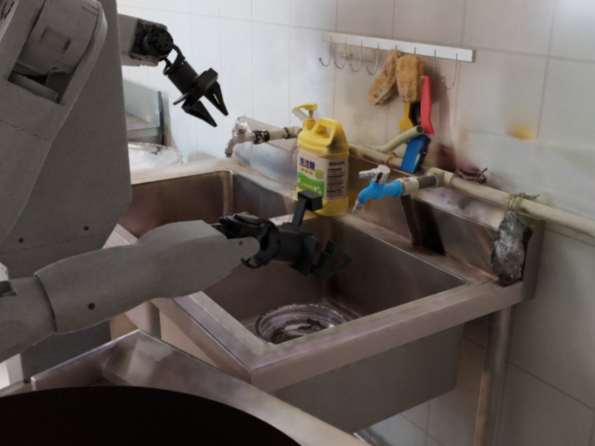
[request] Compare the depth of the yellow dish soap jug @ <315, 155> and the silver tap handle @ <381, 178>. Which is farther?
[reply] the yellow dish soap jug
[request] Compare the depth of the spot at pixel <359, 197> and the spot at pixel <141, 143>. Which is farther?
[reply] the spot at pixel <141, 143>
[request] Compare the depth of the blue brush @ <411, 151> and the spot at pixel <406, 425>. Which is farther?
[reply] the spot at pixel <406, 425>
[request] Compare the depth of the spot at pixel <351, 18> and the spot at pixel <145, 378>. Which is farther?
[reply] the spot at pixel <351, 18>
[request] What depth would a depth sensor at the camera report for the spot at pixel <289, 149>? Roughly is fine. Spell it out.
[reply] six feet
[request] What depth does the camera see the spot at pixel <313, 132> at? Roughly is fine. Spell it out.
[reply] five feet
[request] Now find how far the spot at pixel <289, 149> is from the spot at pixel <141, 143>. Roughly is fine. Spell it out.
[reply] two feet
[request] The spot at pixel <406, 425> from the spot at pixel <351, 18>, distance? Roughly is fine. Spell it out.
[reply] three feet
